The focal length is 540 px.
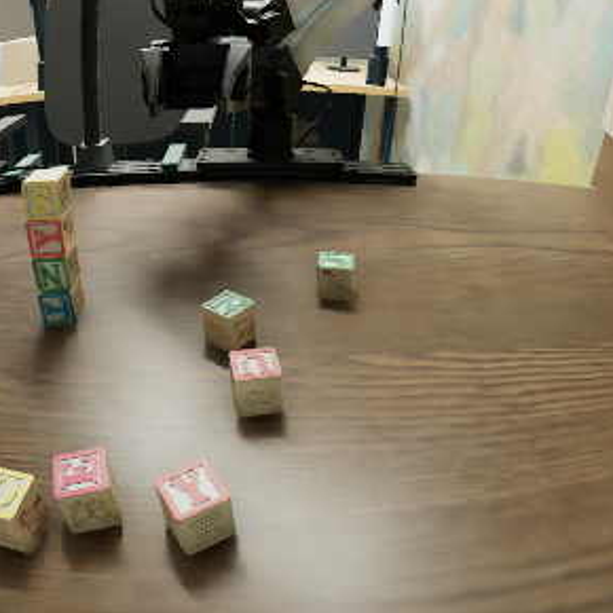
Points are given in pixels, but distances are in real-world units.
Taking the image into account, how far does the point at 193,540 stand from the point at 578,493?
0.221 meters

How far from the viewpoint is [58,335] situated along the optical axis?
1.319ft

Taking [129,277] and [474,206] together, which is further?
[474,206]

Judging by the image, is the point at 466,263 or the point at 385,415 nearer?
the point at 385,415

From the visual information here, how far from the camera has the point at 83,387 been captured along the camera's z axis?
0.351 meters

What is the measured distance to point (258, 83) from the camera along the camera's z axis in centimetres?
62.1

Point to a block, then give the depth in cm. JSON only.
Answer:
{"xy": [9, 510], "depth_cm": 22.5}

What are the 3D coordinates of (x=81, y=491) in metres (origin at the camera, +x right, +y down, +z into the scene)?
(-0.114, 0.088, 0.240)

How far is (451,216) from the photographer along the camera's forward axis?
644mm

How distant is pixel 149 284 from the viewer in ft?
1.550

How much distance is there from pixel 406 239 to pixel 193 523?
0.415 m

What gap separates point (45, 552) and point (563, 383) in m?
0.364

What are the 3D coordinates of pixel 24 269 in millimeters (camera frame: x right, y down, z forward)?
(-286, -39, 493)

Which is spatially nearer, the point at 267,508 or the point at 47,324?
the point at 267,508

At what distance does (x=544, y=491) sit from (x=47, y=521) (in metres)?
0.284

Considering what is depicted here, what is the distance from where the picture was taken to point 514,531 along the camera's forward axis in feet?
0.845

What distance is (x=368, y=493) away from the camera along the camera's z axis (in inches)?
11.17

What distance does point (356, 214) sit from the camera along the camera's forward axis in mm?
630
